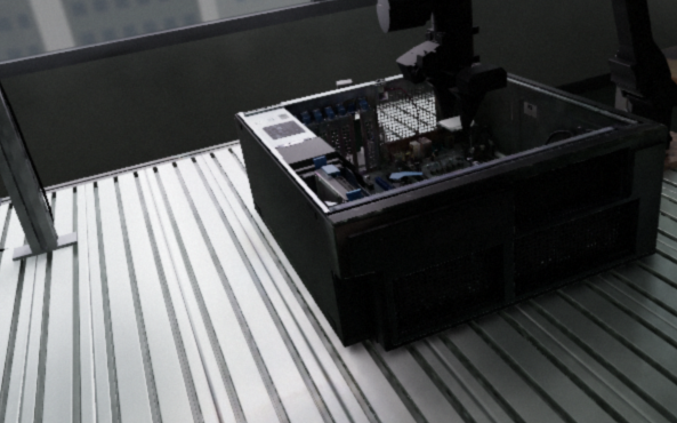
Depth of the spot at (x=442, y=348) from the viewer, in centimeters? about 70.7 cm
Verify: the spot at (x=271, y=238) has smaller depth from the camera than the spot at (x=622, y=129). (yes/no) no
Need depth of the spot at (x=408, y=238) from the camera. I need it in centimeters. about 64.9 cm
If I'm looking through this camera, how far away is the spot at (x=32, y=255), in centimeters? about 104.4 cm
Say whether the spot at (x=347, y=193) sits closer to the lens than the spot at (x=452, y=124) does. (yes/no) yes
